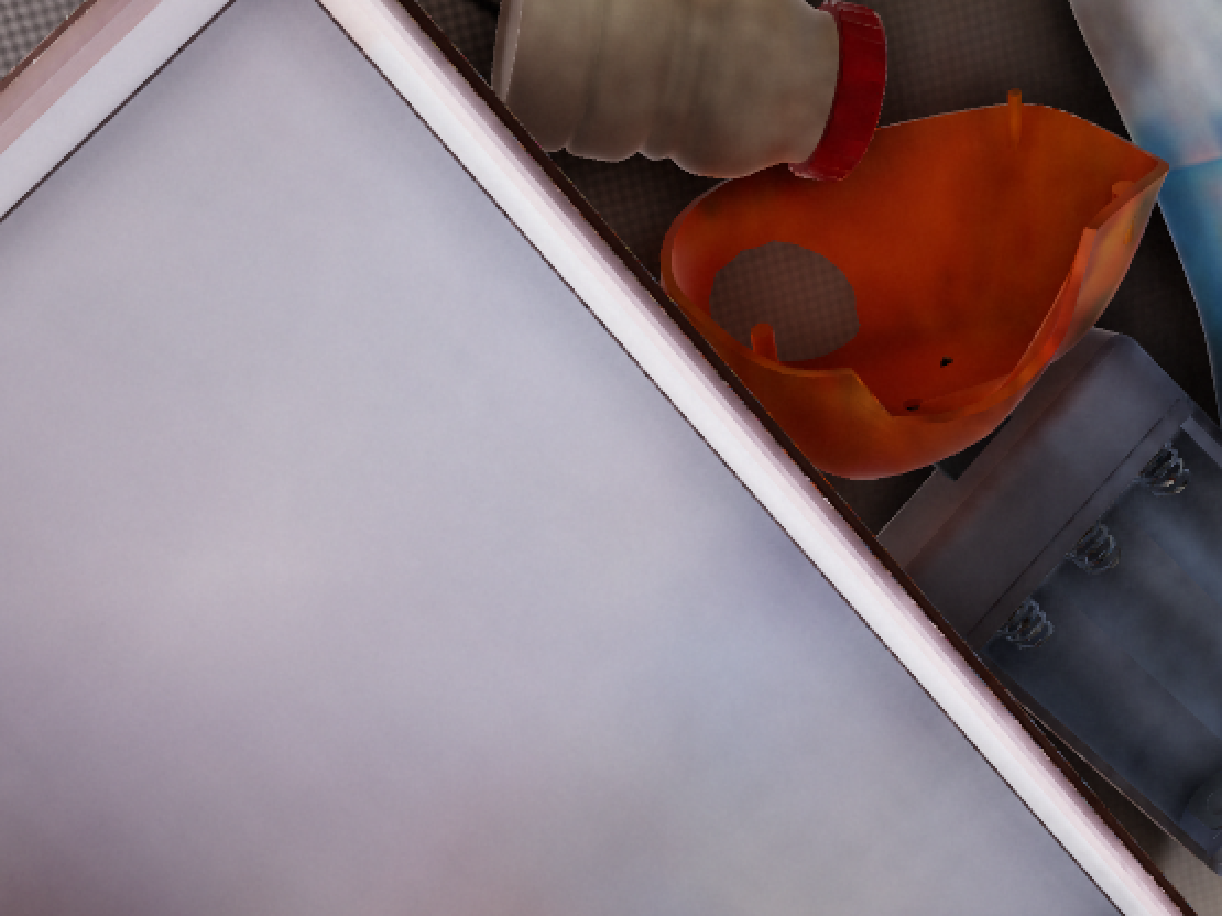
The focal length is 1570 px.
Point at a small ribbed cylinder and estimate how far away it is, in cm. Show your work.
Location: (591, 9)
Edges: (495, 32), (884, 91)
Apparent size = sqrt((884 - 495)^2 + (91 - 32)^2) = 393 px
Actual size: about 4.9 cm
Depth = focal length * actual size / apparent size = 1570 * 4.9 / 393 = 19.6 cm
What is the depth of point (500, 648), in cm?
22.0
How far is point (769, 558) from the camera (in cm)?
22.4
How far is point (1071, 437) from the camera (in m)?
0.21
